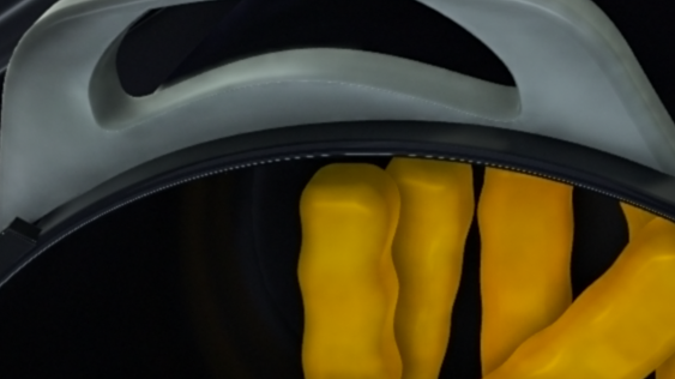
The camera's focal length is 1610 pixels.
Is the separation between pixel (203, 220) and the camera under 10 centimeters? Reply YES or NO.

NO

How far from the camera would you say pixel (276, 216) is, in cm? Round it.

In this image, the depth of pixel (276, 216) is roughly 24 centimeters.

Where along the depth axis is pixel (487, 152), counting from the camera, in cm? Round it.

The range from the camera to pixel (487, 152) is 13 centimeters.

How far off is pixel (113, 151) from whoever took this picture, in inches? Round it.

The estimated depth of pixel (113, 151) from the camera is 6 inches.

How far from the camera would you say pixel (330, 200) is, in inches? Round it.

Seen from the camera, pixel (330, 200) lies at a depth of 8 inches.

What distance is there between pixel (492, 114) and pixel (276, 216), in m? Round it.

Pixel (492, 114) and pixel (276, 216) sit about 0.11 meters from each other.

